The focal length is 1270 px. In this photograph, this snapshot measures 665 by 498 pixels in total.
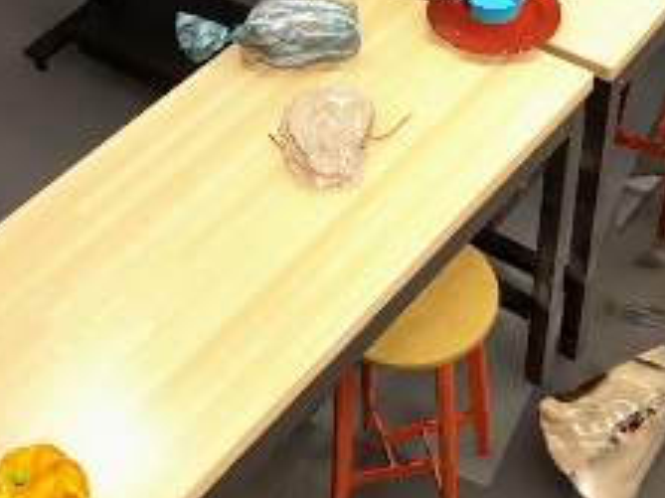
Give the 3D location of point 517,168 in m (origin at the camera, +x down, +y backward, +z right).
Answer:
(-0.143, -2.232, 0.328)

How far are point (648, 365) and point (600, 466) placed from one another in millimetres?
269

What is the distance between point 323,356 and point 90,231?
0.467m

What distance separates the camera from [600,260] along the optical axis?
3.251 metres

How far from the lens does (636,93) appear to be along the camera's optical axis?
12.062 ft

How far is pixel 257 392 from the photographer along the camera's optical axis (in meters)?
1.874

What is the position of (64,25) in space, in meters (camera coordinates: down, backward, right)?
(-0.670, -3.840, -0.801)

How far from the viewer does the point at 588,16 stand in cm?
242.3

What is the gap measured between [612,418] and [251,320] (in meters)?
1.082

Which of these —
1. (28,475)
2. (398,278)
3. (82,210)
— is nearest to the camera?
(28,475)

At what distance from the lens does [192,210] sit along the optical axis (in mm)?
2130

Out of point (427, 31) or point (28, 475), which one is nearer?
point (28, 475)

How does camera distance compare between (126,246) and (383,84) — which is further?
(383,84)

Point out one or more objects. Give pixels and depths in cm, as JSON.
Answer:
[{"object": "bread bag", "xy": [329, 22], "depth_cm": 229.9}]

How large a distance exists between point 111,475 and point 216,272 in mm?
387

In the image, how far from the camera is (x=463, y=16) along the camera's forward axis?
2.430 m

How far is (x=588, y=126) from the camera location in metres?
2.483

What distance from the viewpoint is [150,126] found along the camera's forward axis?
2273 mm
